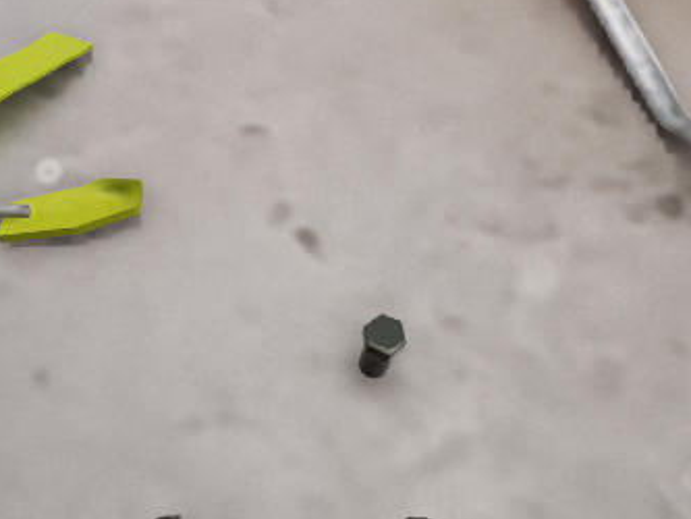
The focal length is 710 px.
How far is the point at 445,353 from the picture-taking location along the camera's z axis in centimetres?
21.3

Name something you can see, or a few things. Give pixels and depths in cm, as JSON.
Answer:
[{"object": "dark grey bolt", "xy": [382, 333], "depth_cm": 18.8}, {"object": "silver double ended wrench", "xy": [654, 79], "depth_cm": 26.2}]

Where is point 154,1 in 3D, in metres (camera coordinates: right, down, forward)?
(-0.075, -0.100, 0.270)

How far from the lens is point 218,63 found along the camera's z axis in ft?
0.847

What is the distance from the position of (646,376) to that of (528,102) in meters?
0.100

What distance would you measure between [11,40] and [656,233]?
23.3cm

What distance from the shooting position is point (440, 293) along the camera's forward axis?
0.222 meters

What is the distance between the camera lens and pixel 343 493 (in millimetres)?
190

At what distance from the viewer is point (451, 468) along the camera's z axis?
0.197m

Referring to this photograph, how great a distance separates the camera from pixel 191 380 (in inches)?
7.88

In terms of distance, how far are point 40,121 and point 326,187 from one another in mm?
104

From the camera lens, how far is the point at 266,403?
199mm

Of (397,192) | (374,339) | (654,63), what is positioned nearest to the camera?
(374,339)

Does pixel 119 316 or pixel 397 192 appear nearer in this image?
pixel 119 316

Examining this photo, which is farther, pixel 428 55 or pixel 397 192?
pixel 428 55

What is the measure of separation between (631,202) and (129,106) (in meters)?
0.169

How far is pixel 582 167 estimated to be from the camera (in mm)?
250

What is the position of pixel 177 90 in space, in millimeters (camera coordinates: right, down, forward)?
(-61, -60, 250)
